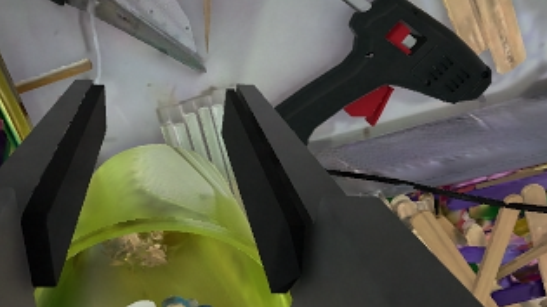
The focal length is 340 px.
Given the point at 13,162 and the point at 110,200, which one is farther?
the point at 110,200

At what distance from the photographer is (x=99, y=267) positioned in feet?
0.782

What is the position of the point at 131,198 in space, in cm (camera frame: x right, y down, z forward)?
(-7.5, 2.4, 16.8)

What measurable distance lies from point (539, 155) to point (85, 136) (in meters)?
0.243

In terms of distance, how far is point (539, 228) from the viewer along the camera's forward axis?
23.8 centimetres

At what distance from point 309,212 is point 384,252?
1.1 cm

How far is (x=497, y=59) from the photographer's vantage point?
269 millimetres

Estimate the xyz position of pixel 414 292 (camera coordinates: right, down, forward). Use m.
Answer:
(0.010, 0.011, 0.034)

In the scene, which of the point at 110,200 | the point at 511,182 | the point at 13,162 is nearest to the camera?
the point at 13,162

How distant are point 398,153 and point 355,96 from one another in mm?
50

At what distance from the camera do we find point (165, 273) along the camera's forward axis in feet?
0.890

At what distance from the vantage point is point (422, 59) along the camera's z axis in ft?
0.758

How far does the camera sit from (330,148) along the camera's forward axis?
27.2cm

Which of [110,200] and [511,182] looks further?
[511,182]

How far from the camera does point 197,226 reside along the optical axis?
0.499ft

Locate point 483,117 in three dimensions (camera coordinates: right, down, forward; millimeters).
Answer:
(126, -28, 279)

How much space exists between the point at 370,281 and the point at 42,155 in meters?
0.043

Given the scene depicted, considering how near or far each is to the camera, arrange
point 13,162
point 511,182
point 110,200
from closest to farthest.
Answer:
point 13,162
point 110,200
point 511,182

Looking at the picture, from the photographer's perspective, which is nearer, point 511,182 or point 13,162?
point 13,162

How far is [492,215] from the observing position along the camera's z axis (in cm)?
24.2

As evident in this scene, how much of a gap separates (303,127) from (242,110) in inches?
6.56

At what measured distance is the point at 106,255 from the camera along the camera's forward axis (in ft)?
0.820
